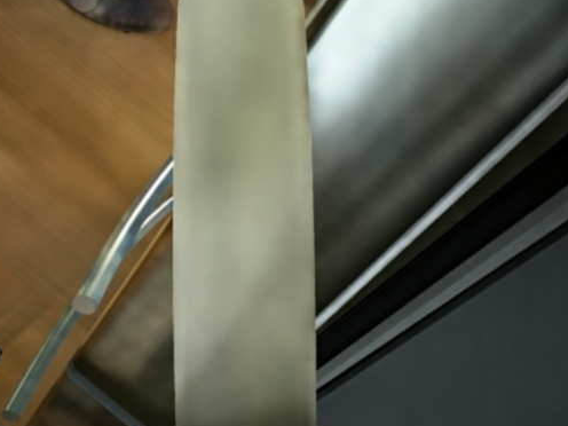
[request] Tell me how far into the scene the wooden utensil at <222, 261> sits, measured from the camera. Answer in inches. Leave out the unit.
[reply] 3.0
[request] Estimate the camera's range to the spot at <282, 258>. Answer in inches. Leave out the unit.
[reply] 3.0
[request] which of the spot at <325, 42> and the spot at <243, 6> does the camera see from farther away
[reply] spot at <325, 42>
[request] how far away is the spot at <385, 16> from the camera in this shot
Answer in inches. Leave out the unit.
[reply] 7.4
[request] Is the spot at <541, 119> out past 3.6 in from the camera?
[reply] Yep
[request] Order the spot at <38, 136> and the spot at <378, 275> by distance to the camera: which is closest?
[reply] spot at <378, 275>
